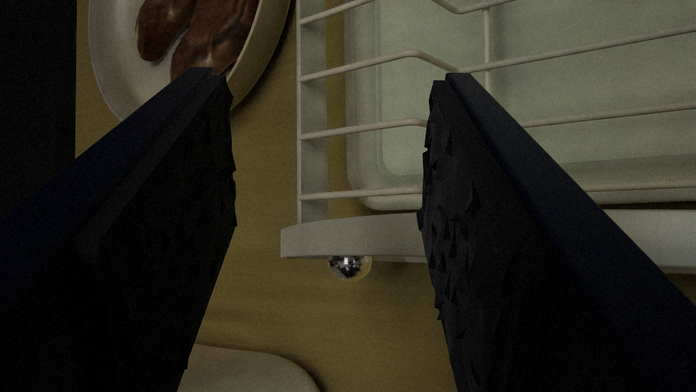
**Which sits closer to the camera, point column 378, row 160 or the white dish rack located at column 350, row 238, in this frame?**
white dish rack located at column 350, row 238

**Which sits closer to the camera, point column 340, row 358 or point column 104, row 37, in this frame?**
point column 340, row 358

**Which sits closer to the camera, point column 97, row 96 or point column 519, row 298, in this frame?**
point column 519, row 298

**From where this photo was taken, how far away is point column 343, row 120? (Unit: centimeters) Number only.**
35.6

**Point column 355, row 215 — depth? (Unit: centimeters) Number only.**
34.6

